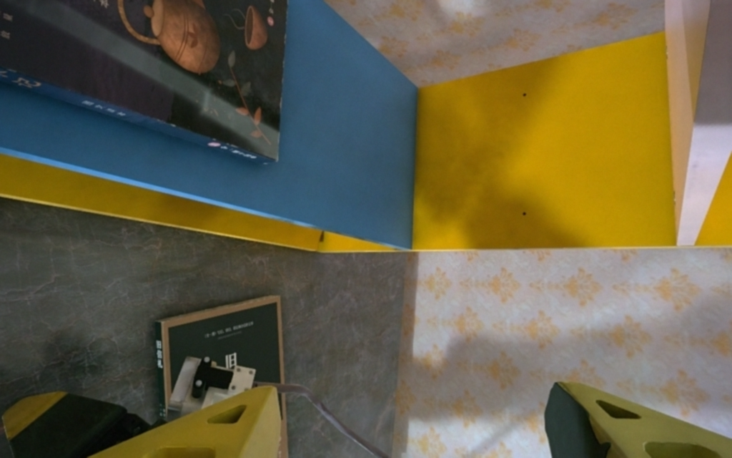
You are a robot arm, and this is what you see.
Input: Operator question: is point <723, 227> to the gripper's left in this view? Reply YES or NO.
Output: NO
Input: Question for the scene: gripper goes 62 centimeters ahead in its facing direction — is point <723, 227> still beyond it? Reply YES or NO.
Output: NO
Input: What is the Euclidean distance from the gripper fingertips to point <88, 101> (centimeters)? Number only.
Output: 21.4
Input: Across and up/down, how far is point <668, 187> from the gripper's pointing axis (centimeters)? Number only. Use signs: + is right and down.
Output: 25.5, 9.0
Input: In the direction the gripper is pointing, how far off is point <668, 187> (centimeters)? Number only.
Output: 29.6
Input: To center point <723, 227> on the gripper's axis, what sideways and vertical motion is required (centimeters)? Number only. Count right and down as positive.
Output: 28.3, 10.7
